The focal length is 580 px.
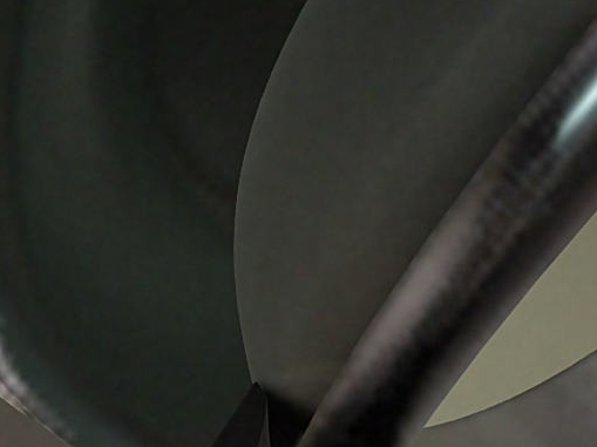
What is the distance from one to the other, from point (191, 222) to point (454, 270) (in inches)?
9.00

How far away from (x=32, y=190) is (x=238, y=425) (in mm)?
69

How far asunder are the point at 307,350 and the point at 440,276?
4.3 centimetres

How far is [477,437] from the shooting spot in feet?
0.708

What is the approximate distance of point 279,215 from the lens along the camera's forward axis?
0.306 ft

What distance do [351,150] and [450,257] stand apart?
39 millimetres

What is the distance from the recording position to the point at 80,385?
148mm

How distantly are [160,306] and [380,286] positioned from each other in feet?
0.520

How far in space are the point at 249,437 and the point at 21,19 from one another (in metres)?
0.077

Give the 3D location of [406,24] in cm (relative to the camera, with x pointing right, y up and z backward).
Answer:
(1.3, 2.5, -7.6)

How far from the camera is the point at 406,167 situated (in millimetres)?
67

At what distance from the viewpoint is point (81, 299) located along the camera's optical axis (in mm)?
153

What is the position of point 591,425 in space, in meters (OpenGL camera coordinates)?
(0.110, -0.077, -0.222)

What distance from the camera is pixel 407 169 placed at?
0.221 feet

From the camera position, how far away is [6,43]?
0.095 metres

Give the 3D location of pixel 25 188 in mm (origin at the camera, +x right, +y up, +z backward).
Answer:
(-56, 7, -117)

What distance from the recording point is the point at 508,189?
39 mm

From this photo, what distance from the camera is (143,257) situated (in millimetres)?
215
